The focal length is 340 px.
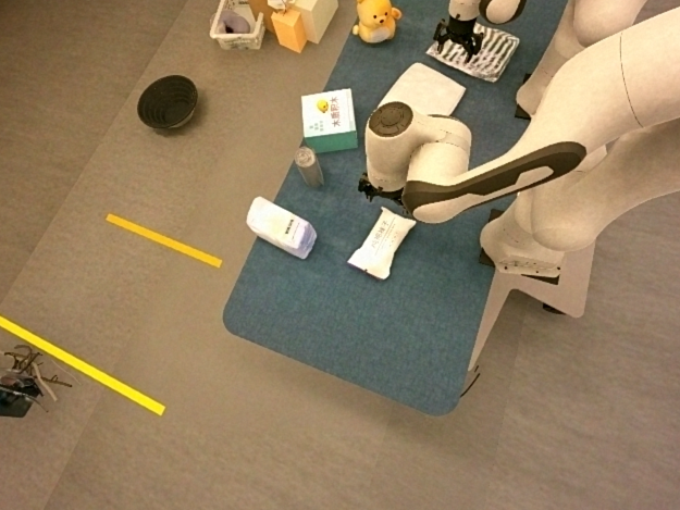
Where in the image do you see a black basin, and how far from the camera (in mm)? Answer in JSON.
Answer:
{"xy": [188, 95], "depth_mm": 2162}

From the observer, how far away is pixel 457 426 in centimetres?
152.1

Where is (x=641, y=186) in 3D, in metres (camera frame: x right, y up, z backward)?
(0.448, 0.104, -0.516)

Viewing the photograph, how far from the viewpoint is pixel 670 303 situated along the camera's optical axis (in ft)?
5.12

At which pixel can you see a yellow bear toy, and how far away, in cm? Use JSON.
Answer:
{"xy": [373, 19], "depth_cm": 107.9}

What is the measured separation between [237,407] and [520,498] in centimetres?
126.5

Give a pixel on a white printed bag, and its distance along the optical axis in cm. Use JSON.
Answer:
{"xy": [380, 256], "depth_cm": 97.3}

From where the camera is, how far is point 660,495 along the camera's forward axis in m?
1.38

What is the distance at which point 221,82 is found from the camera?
2232 millimetres

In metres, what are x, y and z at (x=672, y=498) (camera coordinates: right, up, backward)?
(1.268, -0.928, -1.377)

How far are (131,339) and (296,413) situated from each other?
98.3 cm

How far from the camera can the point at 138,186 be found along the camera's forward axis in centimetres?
207.2

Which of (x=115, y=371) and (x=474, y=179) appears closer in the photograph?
(x=474, y=179)

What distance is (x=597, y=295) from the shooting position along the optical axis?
5.259 feet

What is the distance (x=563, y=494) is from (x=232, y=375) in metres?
1.49

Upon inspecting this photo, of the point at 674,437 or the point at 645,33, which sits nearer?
the point at 645,33

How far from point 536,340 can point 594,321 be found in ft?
0.89

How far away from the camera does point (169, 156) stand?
83.06 inches

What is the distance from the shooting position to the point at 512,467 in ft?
4.79

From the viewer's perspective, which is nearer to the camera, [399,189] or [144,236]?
[399,189]
